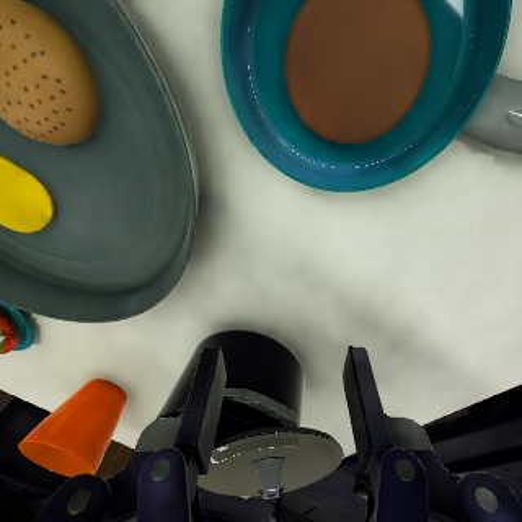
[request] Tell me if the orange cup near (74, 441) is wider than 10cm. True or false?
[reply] False.
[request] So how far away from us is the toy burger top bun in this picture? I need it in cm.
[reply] 14.7cm.
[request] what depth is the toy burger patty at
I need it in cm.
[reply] 12.8cm.
